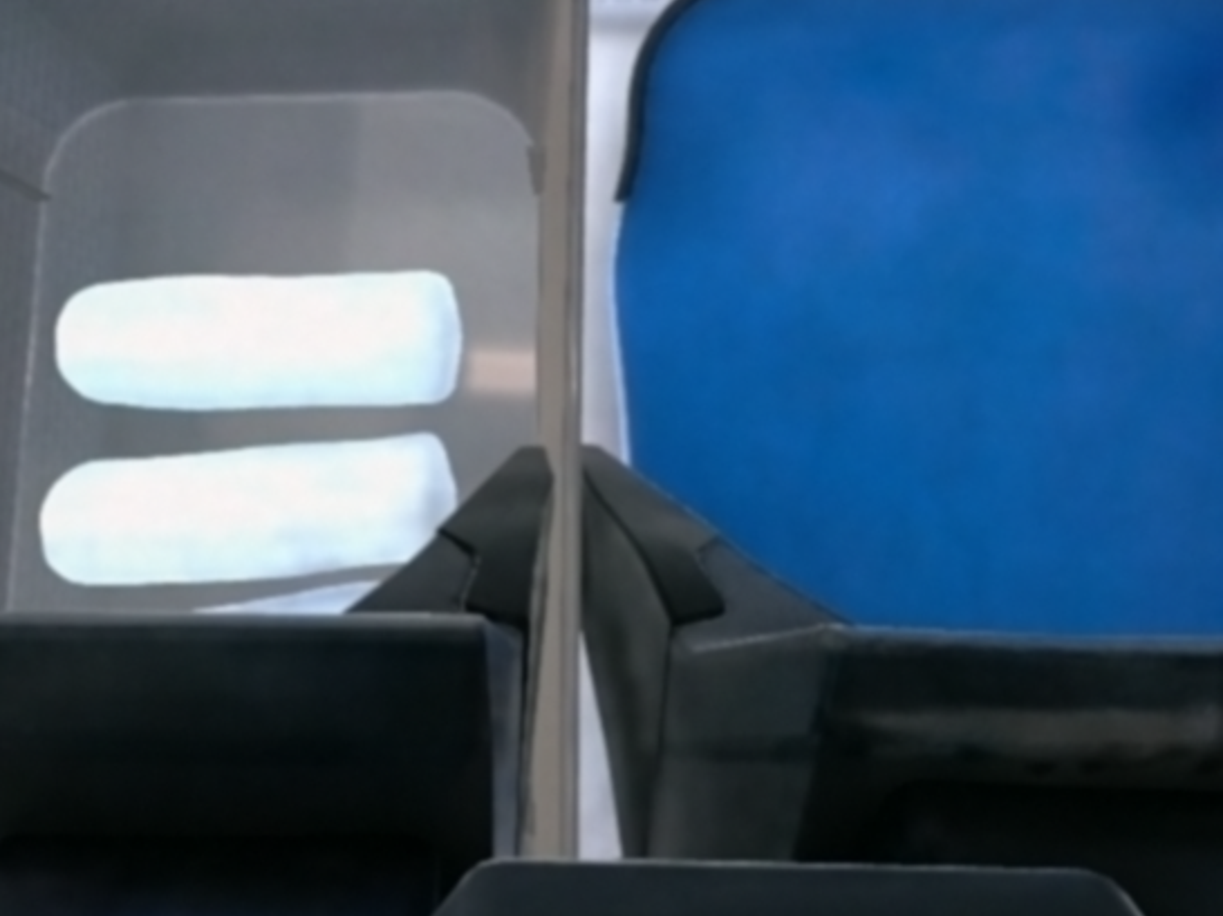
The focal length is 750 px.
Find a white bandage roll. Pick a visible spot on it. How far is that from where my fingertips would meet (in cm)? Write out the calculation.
Where the fingertips would meet: pixel (557, 486), depth ~ 11.0 cm
White bandage roll: pixel (173, 348), depth ~ 14.3 cm
Ahead = object depth - fingertip depth = 14.3 - 11.0 = 3.3 cm
Right of the fingertips ~ -7.1 cm
Down from the fingertips ~ -2.3 cm
Total distance = sqrt(ahead**2 + right**2 + down**2) = sqrt(3.3**2 + (-7.1)**2 + (-2.3)**2) = 8.2 cm
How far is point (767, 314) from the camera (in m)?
0.145
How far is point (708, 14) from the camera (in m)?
0.166
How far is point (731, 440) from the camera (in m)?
0.147
